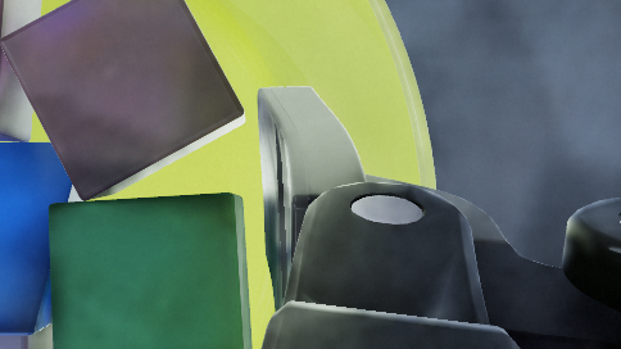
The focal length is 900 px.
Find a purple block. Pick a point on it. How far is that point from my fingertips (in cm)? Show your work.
Where the fingertips would meet: pixel (120, 166), depth ≈ 11.4 cm
Purple block: pixel (123, 119), depth ≈ 12.2 cm
Forward = object depth − fingertip depth = 12.2 − 11.4 = 0.8 cm
Right of the fingertips ≈ 0.0 cm
Down from the fingertips ≈ -0.6 cm
Total distance = √(forward² + right² + down²) = √(0.8² + 0.0² + (-0.6)²) = 1.0 cm
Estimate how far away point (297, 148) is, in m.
0.087
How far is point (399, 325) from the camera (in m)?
0.043
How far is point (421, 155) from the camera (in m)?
0.100
